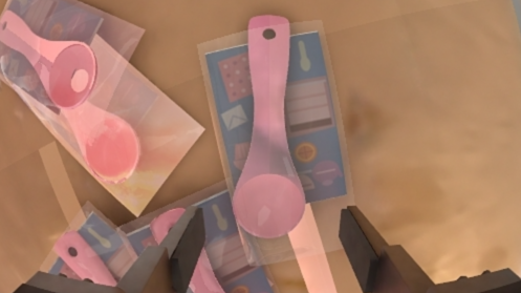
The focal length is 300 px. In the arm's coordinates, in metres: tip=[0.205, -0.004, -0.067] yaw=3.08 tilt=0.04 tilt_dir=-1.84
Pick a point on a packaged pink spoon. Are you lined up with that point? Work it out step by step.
Packaged pink spoon: at (81, 58)
Where the gripper would land: (271, 207)
Offset right in the picture: about -0.099 m
Offset up in the picture: about 0.078 m
Picture right, in the arm's axes = (cos(yaw), sin(yaw)) = (cos(3.08), sin(3.08)) = (-0.998, 0.062)
Picture up, in the arm's axes = (-sin(yaw), cos(yaw)) = (-0.062, -0.998)
Move = offset right * picture right + offset up * picture up = -0.099 * (-0.998, 0.062) + 0.078 * (-0.062, -0.998) = (0.094, -0.084) m
Goal = tip + move = (0.205, -0.004) + (0.094, -0.084) = (0.299, -0.088) m
Length of the move = sqrt(0.094^2 + (-0.084)^2) = 0.126 m
Lined up (within 0.02 m)? 0.126 >= 0.02, so no
